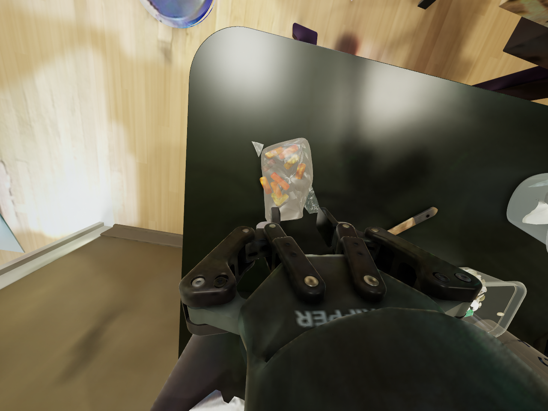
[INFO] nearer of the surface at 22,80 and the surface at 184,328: the surface at 184,328
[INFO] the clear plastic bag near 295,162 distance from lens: 11 inches
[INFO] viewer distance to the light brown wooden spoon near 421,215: 13 inches
